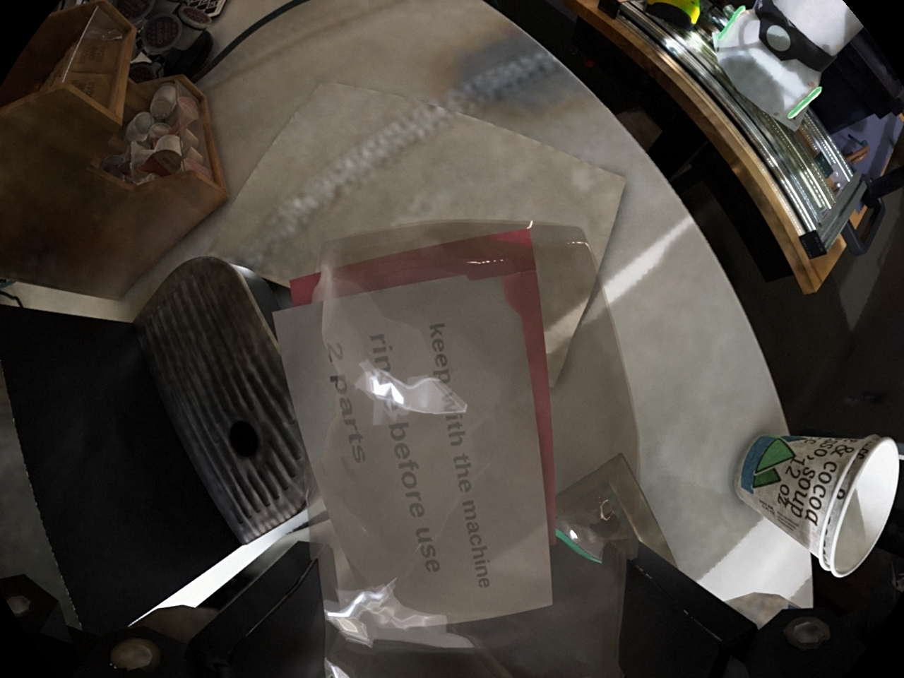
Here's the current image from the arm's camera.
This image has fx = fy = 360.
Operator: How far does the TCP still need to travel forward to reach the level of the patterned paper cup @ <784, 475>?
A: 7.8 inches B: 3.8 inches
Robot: B: 3.8 inches
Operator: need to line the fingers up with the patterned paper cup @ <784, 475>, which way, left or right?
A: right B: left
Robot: A: right
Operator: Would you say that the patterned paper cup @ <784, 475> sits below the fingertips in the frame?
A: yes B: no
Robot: B: no
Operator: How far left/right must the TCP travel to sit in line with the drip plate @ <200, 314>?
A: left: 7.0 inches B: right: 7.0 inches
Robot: A: left: 7.0 inches
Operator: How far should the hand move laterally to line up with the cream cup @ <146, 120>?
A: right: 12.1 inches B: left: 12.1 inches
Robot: B: left: 12.1 inches
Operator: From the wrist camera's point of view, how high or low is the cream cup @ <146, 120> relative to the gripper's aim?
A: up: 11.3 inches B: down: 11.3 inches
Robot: A: up: 11.3 inches
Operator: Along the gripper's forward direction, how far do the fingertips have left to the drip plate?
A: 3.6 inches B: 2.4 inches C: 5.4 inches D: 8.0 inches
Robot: C: 5.4 inches
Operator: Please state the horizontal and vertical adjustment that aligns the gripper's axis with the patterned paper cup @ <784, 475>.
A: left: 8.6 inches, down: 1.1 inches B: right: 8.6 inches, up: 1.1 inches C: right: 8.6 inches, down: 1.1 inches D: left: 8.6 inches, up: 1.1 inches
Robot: C: right: 8.6 inches, down: 1.1 inches
